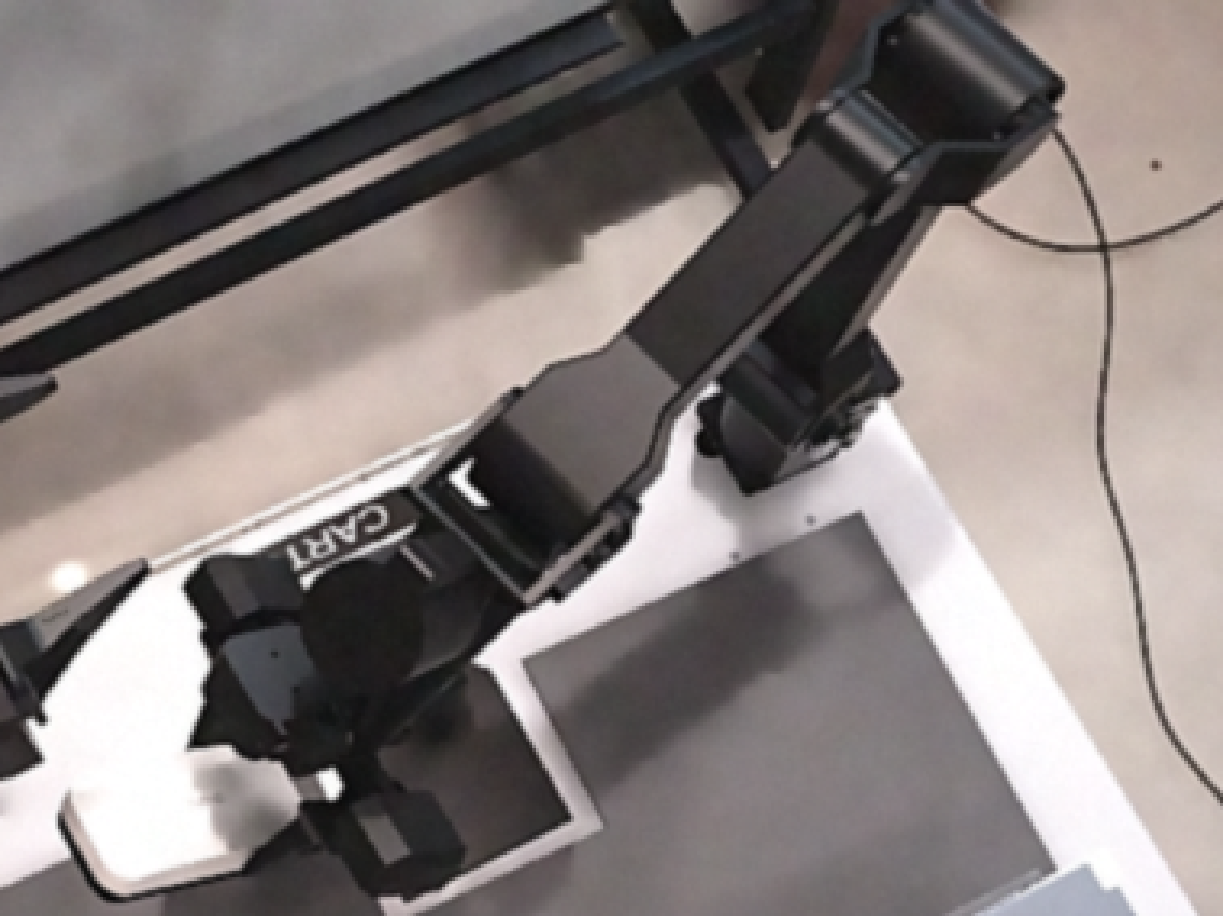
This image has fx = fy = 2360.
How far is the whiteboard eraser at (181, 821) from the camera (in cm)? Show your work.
Physical span ≈ 6.5 cm
Opposite edges: (166, 754), (196, 886)
Span in the image = sqrt((196 - 166)^2 + (886 - 754)^2) = 135 px
Distance from the camera = focal length * physical span / span in the image = 2360 * 6.5 / 135 = 113.6 cm
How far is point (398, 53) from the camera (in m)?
1.690
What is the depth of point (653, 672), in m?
1.342
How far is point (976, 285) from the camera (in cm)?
226.4
